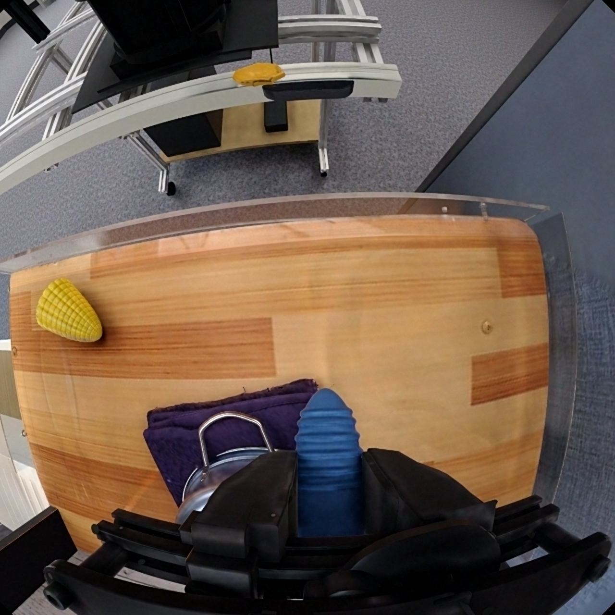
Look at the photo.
Prompt: Tell me whether the point at (115, 443) is closer to the camera than the point at (402, 146).
Response: Yes

Prompt: Tell me whether the yellow toy food near (54, 316) is closer to the camera than the point at (83, 501).
Response: Yes

Prompt: Tell me whether the point at (129, 491) is closer to the camera than the point at (173, 611).
Response: No

Prompt: camera to the point at (220, 238) distance pls
In cm, please. Just the number.
Response: 15

Prompt: How far is it from the point at (83, 501) over to the yellow toy food near (54, 316)? In cm, please. Just the number.
Response: 15

Prompt: Let me know whether the point at (440, 454) is farther from the camera than 20 centimeters.
Response: No

